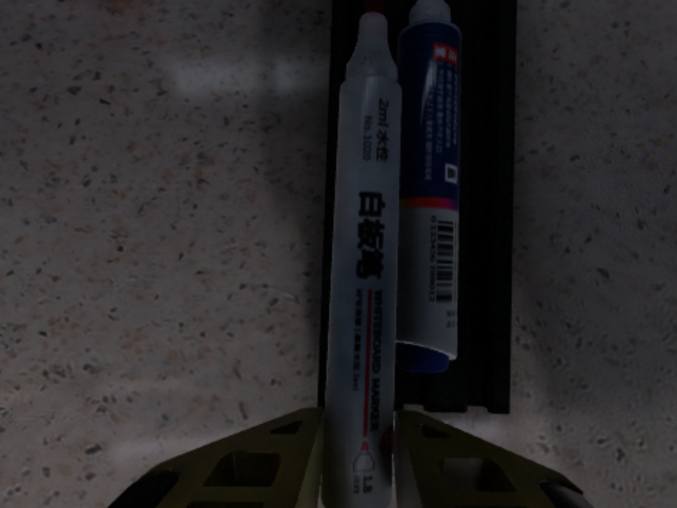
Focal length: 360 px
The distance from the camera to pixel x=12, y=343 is 14 cm.
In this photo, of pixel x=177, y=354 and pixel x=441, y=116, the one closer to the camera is pixel x=441, y=116.
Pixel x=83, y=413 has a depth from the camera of 14 cm.
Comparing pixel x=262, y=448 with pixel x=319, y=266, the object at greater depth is pixel x=319, y=266.
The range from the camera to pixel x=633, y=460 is 12 cm.
